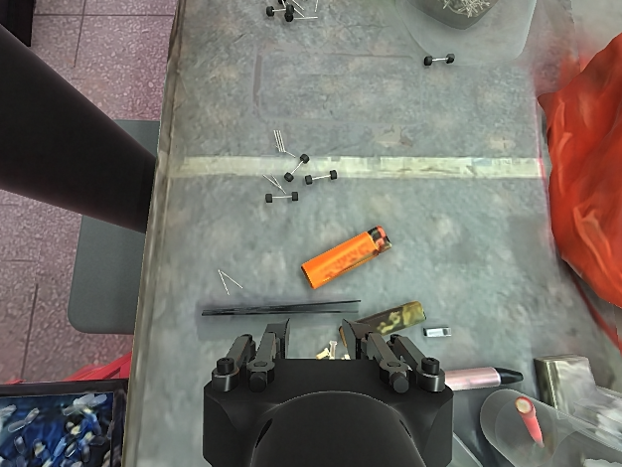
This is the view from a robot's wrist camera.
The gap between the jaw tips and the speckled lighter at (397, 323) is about 77 millimeters.
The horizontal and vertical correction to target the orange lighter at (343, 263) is 25 millimeters to the right and 41 millimeters up.
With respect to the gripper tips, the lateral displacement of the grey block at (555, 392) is 196 millimeters to the right.
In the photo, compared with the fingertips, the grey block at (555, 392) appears lower.
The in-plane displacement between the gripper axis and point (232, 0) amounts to 87 millimeters to the left and 317 millimeters up.
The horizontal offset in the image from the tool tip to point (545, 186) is 226 millimeters to the right.
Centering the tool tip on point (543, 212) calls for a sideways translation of 219 millimeters to the right.
